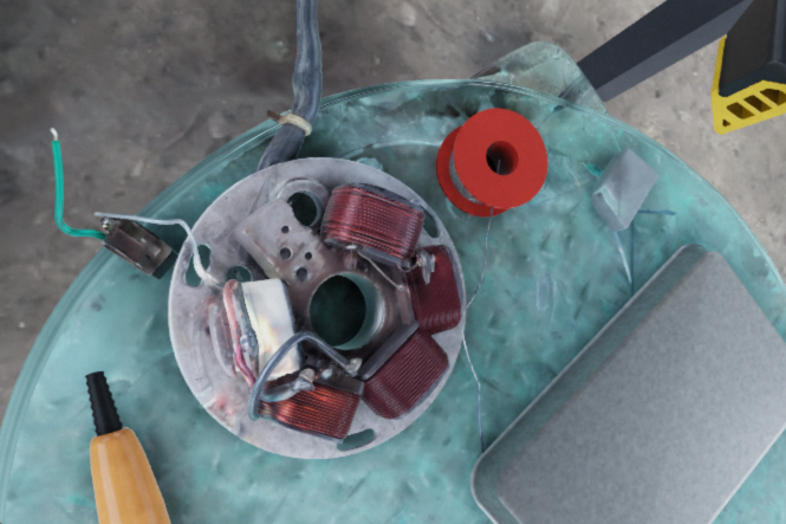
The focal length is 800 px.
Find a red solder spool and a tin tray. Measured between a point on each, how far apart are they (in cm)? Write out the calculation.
Red solder spool: pixel (514, 150), depth ≈ 36.8 cm
Tin tray: pixel (684, 413), depth ≈ 40.1 cm
Offset across the image ≈ 15.2 cm
Depth offset = 40.1 - 36.8 = 3.3 cm
Distance = sqrt(offset across the image^2 + depth offset^2) = sqrt(15.2^2 + 3.3^2) = 15.6 cm
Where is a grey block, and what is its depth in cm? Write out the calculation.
Pixel: (621, 174)
Opposite edges: (603, 219), (640, 157)
Apparent size = sqrt((640 - 603)^2 + (219 - 157)^2) = 72 px
True size ≈ 3.7 cm
Depth = focal length * true size / apparent size = 800 * 3.7 / 72 = 41.1 cm
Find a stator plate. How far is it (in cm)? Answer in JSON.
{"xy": [301, 389], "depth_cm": 29.8}
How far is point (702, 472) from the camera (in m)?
0.403
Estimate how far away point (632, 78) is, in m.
0.861
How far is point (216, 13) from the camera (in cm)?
79.2
